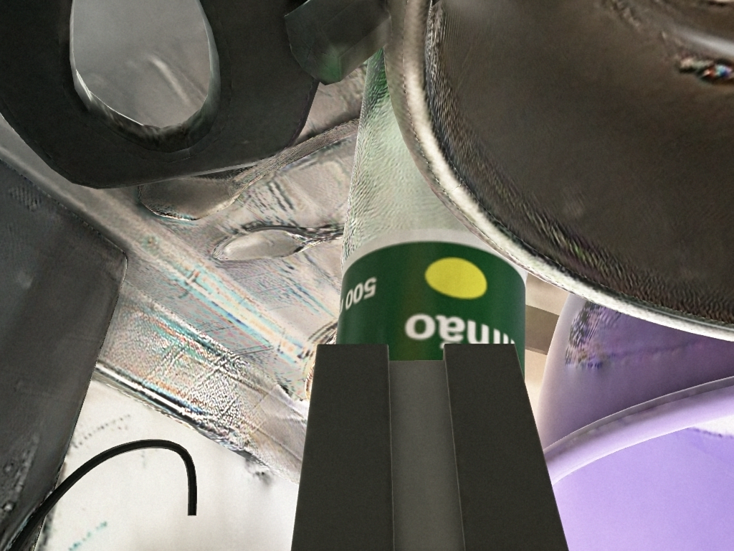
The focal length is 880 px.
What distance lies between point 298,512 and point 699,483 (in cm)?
47.2

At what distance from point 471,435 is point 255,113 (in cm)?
9.5

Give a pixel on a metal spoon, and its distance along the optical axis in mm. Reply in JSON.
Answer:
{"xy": [271, 245], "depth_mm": 484}

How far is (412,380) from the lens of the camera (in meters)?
0.08

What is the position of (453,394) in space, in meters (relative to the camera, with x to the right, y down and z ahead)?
(0.007, 0.010, 0.077)

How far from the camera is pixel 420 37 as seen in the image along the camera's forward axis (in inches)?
5.60

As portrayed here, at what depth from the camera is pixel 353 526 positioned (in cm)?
6.6

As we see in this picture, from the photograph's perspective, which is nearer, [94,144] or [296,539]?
[296,539]

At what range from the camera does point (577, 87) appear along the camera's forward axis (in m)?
0.22

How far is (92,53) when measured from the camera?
1.205 ft

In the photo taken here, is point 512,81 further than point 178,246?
No

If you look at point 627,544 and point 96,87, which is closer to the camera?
point 96,87

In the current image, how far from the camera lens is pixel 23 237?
0.42 meters

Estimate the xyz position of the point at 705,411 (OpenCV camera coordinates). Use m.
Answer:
(0.097, 0.039, 0.254)

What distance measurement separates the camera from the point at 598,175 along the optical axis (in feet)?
0.71

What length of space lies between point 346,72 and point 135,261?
1.232ft

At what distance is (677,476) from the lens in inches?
19.13

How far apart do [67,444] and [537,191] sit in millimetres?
319
